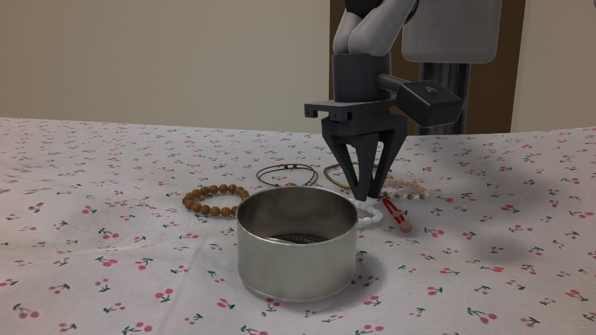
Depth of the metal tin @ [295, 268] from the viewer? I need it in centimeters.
40.8 cm
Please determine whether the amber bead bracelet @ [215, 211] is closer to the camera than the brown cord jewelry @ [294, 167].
Yes
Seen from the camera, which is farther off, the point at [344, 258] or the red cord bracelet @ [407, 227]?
The red cord bracelet @ [407, 227]
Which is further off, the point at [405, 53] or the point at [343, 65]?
The point at [405, 53]
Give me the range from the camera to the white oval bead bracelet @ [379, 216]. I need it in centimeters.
54.1 cm
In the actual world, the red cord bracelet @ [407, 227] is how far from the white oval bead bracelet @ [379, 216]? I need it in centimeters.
3.5 cm
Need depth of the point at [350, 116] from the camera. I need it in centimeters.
49.9 cm
